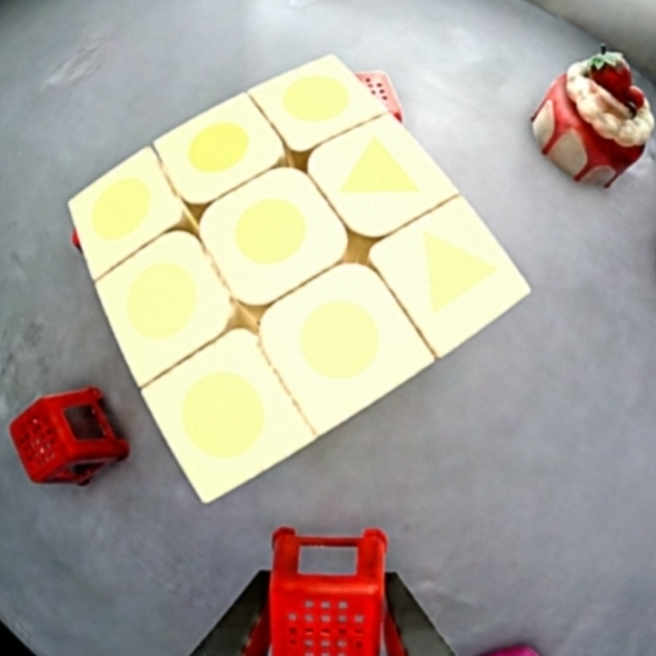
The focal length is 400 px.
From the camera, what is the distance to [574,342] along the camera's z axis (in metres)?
0.168

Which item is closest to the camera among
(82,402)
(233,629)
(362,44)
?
(233,629)

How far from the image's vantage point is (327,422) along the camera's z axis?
0.259 feet

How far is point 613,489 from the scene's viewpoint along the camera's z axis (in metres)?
0.153

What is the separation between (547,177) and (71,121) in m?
0.300

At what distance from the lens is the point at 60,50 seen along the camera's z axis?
22.0cm

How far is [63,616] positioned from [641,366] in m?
0.343

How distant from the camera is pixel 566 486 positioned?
155 millimetres

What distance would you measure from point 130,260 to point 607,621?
0.273 m

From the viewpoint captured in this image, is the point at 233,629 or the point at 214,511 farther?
the point at 214,511

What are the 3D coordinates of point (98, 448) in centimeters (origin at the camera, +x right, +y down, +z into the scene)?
(-9.7, 5.2, 14.4)

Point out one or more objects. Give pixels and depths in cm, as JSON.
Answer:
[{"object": "red toy stool", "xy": [322, 590], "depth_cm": 8.4}, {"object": "puzzle cube", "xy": [283, 295], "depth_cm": 8.5}]

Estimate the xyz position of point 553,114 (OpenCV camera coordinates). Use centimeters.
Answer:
(11.9, -11.1, 16.4)

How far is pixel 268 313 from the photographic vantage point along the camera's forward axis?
0.083 m

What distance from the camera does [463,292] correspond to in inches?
3.28

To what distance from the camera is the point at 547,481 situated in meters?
0.156

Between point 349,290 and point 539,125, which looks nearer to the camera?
point 349,290

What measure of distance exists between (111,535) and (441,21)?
368 millimetres
